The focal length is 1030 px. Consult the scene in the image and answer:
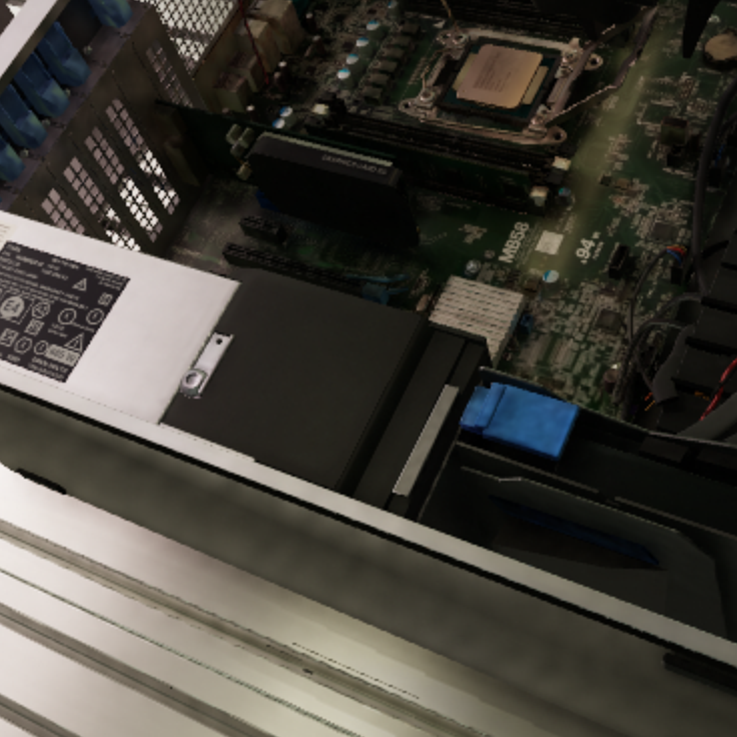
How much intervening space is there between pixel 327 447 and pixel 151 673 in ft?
0.716

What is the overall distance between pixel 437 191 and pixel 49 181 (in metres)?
0.205

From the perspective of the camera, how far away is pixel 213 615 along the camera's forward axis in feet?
1.664

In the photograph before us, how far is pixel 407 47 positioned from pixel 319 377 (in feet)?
1.117

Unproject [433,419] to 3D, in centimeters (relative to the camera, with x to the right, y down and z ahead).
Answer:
(2.2, 1.7, 34.2)

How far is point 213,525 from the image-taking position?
1.439ft

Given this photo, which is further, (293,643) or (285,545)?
(293,643)

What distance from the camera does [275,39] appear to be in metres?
0.654

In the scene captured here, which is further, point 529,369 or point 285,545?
point 529,369

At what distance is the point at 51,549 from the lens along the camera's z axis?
56.0 centimetres

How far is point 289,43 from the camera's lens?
0.652 meters

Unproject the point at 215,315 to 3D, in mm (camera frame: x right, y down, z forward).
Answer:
(-56, -19, 382)

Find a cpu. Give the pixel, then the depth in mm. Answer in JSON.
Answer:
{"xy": [483, 71], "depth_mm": 606}

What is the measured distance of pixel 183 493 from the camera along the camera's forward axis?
0.405 metres

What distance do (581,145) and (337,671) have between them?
0.311 m

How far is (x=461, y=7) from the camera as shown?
64.0 centimetres

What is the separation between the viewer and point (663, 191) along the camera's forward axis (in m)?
0.545
